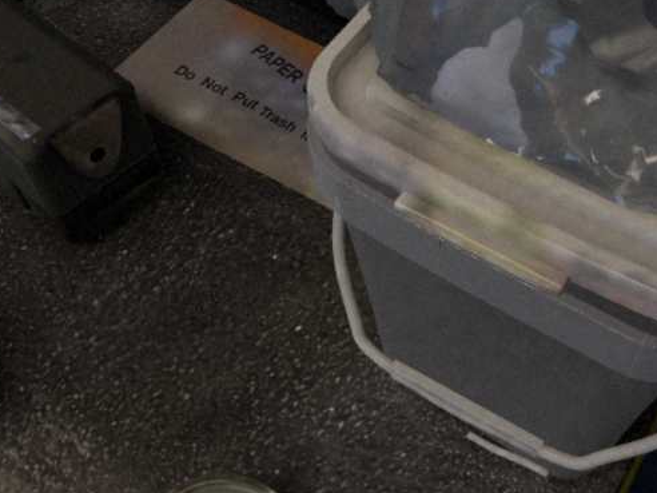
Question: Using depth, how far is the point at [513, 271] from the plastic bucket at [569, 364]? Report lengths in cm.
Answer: Roughly 7.5 cm in a straight line.

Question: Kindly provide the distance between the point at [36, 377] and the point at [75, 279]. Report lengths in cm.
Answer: About 6.9 cm apart.

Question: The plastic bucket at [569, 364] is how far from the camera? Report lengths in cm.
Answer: 35.1 cm, roughly.

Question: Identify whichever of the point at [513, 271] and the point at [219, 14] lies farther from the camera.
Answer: The point at [219, 14].

